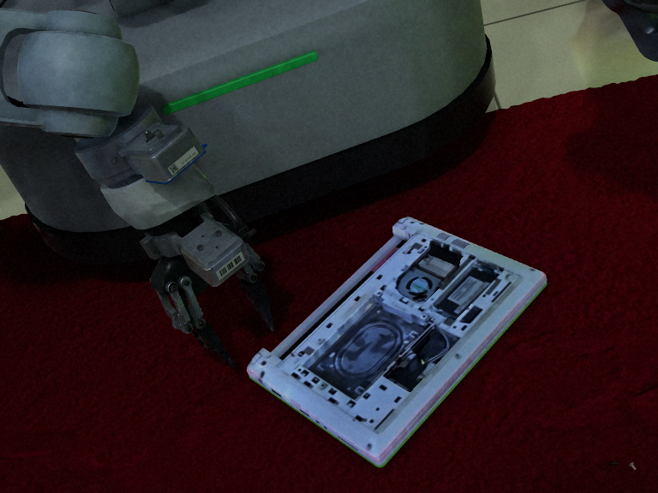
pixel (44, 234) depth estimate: 91.8 cm.
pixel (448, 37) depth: 83.9 cm.
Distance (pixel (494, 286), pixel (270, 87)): 29.3 cm.
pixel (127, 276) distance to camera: 97.9 cm.
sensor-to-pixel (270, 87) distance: 80.1 cm.
